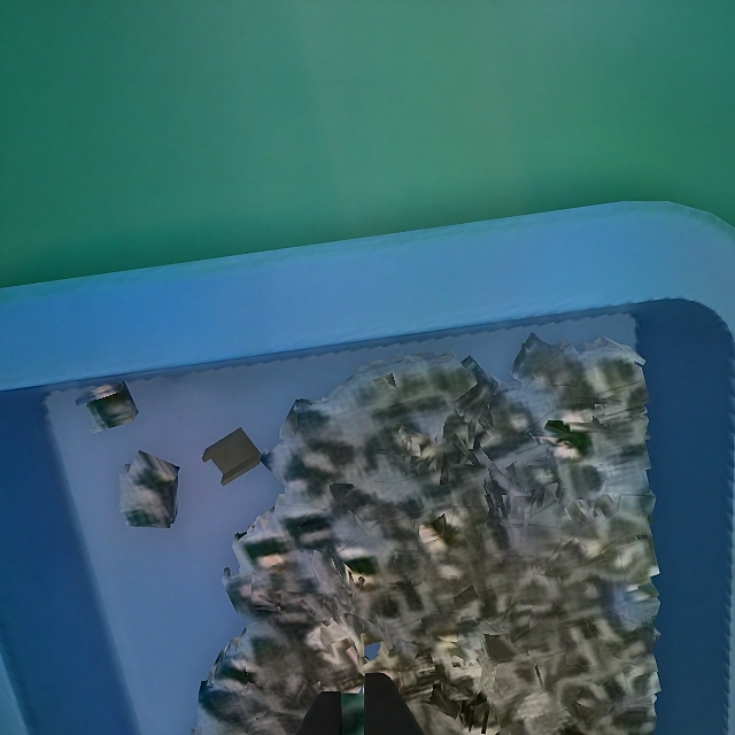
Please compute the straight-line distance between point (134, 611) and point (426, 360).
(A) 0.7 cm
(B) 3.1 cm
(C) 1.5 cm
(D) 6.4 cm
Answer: D
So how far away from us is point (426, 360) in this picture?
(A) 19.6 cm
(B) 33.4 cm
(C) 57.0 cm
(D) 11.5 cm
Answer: D
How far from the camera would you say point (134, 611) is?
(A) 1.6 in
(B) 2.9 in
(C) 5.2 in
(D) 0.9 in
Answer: C
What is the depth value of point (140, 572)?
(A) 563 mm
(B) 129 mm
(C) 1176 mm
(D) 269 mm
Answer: B
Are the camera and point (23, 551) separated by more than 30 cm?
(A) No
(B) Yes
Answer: A
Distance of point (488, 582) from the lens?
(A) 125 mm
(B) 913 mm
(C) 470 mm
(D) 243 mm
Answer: A
